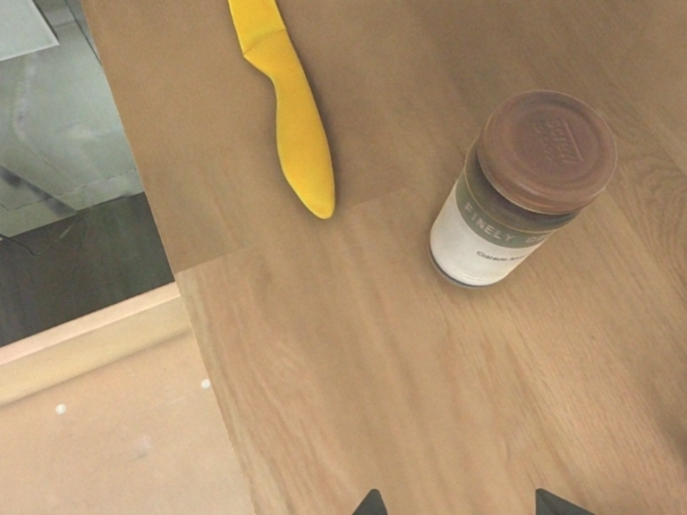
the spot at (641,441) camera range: 9.7 inches
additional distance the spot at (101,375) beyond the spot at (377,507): 12.1 inches
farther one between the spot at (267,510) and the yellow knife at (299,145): The yellow knife at (299,145)
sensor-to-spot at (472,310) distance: 10.5 inches
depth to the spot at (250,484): 9.1 inches
